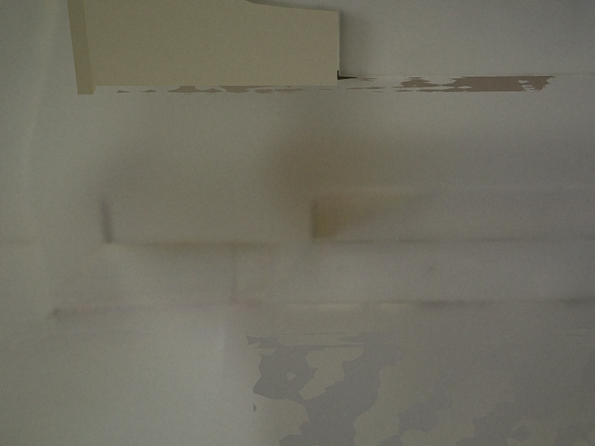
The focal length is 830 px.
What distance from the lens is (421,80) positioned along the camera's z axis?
0.69m

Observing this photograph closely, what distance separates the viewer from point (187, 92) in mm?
689

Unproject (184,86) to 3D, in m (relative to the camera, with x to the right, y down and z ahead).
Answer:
(-0.094, -0.113, 0.686)

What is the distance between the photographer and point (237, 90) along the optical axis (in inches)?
27.16

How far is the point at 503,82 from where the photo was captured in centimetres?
69.3

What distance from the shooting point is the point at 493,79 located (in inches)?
27.22

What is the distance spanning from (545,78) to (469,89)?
0.06 meters

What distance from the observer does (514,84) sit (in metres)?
0.69

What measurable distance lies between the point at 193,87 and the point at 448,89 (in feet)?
0.70

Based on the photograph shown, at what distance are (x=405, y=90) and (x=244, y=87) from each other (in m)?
0.14

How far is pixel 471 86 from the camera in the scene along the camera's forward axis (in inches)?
27.32

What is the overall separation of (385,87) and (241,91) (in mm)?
120

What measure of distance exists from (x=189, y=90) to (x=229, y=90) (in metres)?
0.03

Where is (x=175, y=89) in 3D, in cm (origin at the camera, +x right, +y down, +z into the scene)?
(-10.1, -11.1, 68.7)

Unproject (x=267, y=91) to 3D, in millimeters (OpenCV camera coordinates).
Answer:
(-25, -109, 691)

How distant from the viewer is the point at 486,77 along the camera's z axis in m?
0.69

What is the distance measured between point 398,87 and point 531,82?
4.40 inches

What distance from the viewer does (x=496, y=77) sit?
69.0cm
